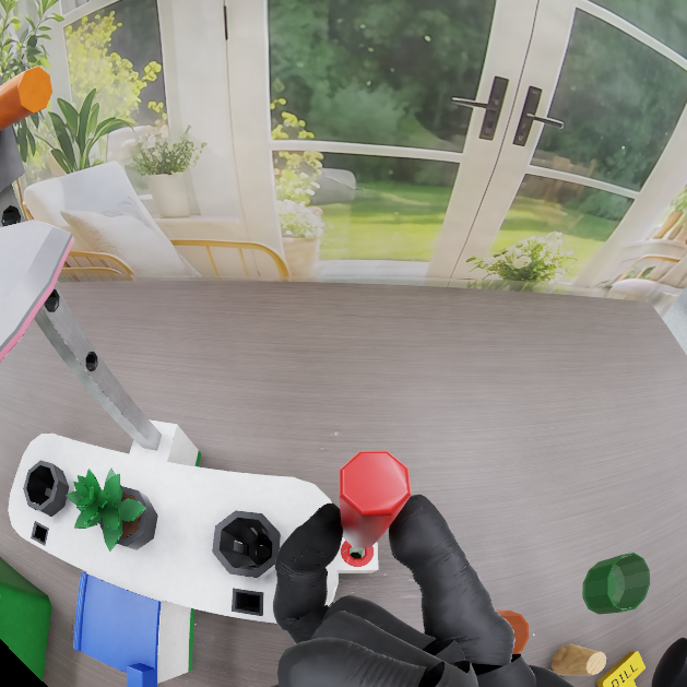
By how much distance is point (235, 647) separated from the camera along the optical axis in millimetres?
194

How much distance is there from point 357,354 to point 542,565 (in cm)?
31.1

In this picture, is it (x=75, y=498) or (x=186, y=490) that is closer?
(x=75, y=498)

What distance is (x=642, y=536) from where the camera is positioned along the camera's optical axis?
0.225m

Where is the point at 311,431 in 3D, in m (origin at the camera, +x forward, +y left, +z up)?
(0.337, 0.033, -0.090)

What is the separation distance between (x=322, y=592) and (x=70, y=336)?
181 mm

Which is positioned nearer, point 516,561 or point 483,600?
point 483,600

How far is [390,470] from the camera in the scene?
0.268ft

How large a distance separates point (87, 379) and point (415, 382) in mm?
319

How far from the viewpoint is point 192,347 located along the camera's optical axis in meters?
0.406

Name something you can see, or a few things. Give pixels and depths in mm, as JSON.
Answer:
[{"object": "wooden plug", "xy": [568, 647], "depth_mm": 165}, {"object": "potted plant", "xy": [128, 511], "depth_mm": 186}, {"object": "octagonal black holder", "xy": [239, 521], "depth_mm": 209}, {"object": "red handle", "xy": [376, 505], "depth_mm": 76}, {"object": "dome", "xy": [629, 580], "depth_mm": 186}]

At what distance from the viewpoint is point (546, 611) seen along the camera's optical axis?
201mm

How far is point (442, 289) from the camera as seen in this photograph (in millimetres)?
487

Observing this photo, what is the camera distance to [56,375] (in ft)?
1.192

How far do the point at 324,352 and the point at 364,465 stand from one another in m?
0.326

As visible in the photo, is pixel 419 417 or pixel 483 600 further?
pixel 419 417

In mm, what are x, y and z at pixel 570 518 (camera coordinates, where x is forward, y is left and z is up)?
(259, -225, -185)

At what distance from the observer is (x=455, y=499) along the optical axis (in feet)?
0.941
